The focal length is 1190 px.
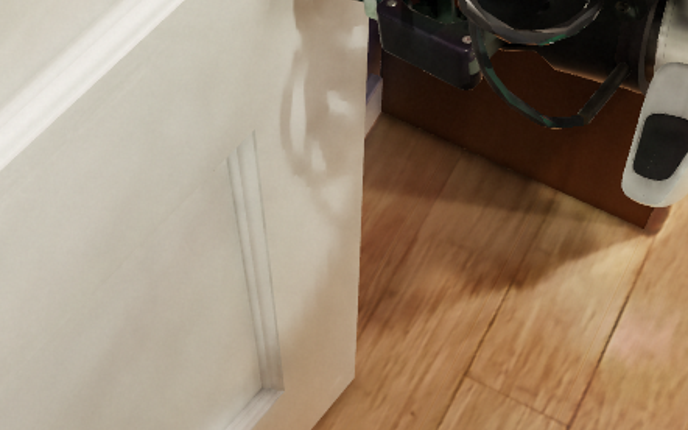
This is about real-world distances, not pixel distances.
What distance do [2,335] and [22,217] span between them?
0.090 meters

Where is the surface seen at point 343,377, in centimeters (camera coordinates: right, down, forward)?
(-0.1, 19.0, 141.2)

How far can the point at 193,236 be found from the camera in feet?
2.747

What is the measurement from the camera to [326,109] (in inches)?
33.67

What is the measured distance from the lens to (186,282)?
877mm

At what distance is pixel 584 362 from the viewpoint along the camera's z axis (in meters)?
1.493

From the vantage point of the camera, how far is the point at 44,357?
754 millimetres

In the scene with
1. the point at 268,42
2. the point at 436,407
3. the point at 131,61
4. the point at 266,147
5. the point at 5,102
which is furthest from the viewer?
the point at 436,407

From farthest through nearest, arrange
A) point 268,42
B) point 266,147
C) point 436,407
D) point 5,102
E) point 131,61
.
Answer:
point 436,407
point 266,147
point 268,42
point 131,61
point 5,102

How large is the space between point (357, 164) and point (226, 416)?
0.324 metres

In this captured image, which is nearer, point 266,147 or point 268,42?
point 268,42

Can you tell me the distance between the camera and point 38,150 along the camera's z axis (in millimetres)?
570

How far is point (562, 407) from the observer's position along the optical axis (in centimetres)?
146.7

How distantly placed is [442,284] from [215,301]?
63.1cm

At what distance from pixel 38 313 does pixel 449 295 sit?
91.5 centimetres

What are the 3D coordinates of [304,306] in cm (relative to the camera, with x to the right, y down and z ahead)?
(-3.7, 8.3, 110.1)

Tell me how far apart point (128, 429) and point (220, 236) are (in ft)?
0.635

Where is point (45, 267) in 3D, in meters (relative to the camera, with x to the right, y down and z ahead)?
(-0.162, 0.028, 0.647)

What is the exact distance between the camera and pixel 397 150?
1631 millimetres

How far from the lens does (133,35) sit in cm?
58.6

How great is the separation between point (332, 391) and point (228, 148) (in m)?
0.703

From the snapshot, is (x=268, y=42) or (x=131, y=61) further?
(x=268, y=42)

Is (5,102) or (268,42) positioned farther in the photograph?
(268,42)
